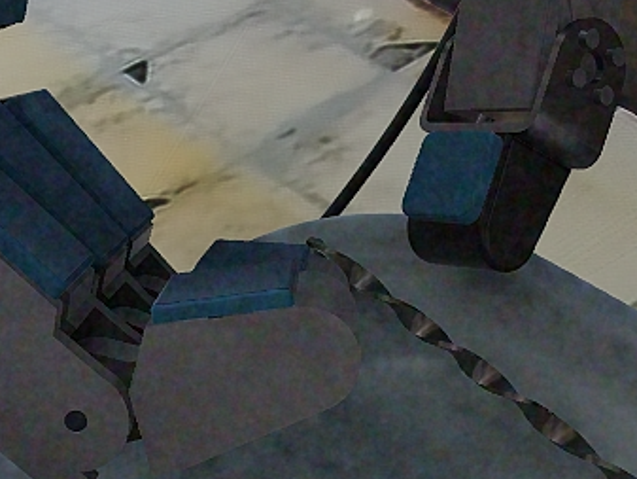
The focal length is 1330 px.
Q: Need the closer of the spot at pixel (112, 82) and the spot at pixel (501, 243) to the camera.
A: Should be the spot at pixel (501, 243).
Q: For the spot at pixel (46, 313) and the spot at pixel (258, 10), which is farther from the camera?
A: The farther one is the spot at pixel (258, 10).
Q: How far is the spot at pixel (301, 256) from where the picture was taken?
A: Maybe 24.1cm.
